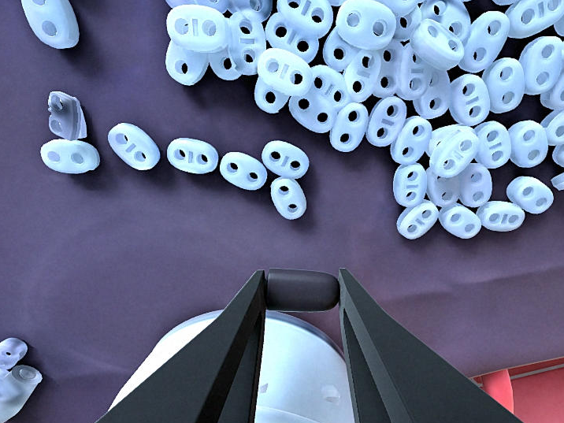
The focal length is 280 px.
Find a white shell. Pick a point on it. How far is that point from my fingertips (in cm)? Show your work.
Where the fingertips would meet: pixel (301, 281), depth ≈ 11.1 cm
White shell: pixel (514, 81), depth ≈ 11.8 cm
Forward = object depth - fingertip depth = 11.8 - 11.1 = 0.7 cm
Right of the fingertips ≈ 9.1 cm
Down from the fingertips ≈ -8.3 cm
Total distance = sqrt(forward^2 + right^2 + down^2) = sqrt(0.7^2 + 9.1^2 + (-8.3)^2) = 12.3 cm
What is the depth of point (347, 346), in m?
0.093
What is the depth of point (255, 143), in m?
0.132
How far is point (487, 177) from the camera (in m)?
0.133
